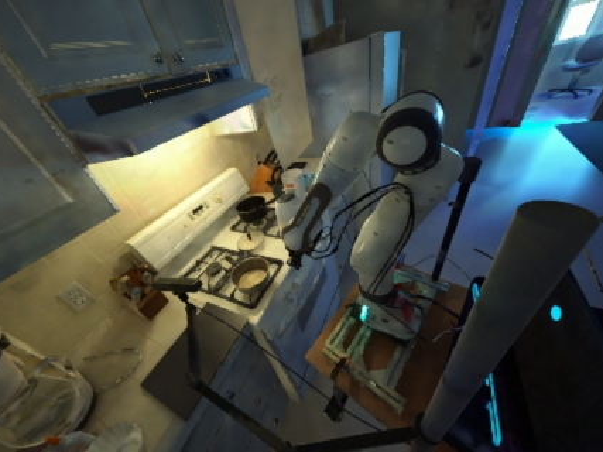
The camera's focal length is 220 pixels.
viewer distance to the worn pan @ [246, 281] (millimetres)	899
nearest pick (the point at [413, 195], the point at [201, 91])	point at [413, 195]
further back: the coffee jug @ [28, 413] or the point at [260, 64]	point at [260, 64]
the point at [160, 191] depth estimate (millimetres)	1017
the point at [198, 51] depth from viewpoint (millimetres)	789
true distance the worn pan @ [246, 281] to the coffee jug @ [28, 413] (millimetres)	643
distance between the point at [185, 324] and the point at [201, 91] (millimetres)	893
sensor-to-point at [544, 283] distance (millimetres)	163
